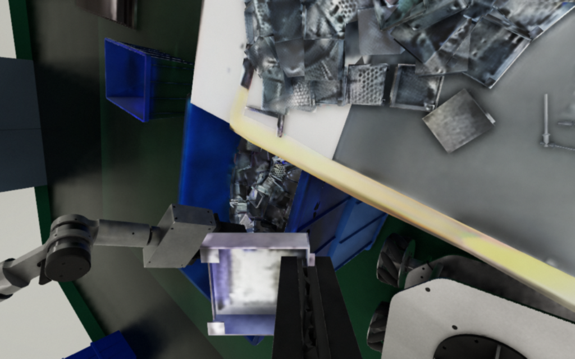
The blue bin seen at (164, 90) and the grey square metal plate seen at (461, 127): distance?
About 162.4 centimetres.
Tell me how far it is between the spot at pixel (382, 255) and the spot at pixel (572, 282).
About 75.6 centimetres.
how far is it the spot at pixel (433, 251) to the spot at pixel (404, 165)
About 88.5 centimetres.
Depth difference? the blue bin seen at (164, 90) vs. the spot at pixel (382, 255).
About 60.3 centimetres.
Can you tell how far the grey square metal plate seen at (461, 127) is from the camera?
About 26.3 centimetres.
